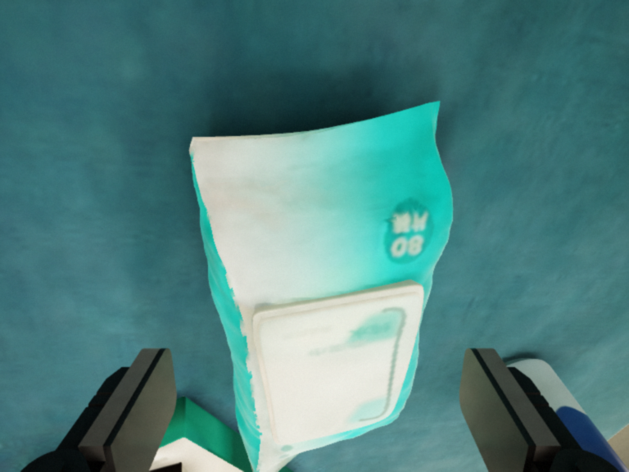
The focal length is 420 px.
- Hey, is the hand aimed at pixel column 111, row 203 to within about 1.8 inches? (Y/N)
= N.
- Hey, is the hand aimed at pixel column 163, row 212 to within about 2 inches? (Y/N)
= N.
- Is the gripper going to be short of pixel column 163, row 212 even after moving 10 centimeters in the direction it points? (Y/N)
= N.
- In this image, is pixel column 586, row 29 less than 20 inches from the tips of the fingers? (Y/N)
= Y.
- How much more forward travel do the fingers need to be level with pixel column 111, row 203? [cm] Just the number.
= 5.1
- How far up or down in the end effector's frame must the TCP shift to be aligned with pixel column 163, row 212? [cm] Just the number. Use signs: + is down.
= -3.1
